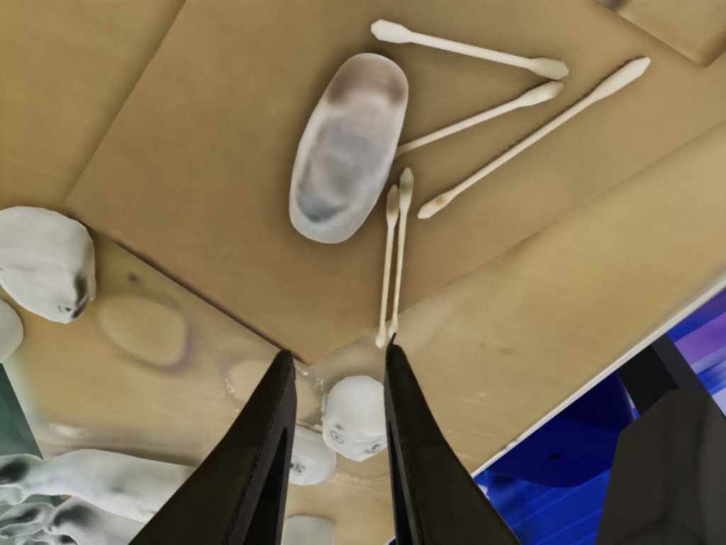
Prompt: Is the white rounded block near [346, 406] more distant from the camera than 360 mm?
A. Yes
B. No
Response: B

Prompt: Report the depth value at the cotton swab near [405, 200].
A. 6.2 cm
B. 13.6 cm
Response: B

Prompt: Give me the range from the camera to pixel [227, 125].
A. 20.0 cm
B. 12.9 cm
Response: B

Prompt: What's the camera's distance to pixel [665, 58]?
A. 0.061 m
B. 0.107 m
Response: B

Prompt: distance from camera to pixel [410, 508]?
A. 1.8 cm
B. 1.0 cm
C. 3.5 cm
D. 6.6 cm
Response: D

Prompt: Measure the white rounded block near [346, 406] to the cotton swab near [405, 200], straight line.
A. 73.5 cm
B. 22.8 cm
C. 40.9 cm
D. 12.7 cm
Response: D

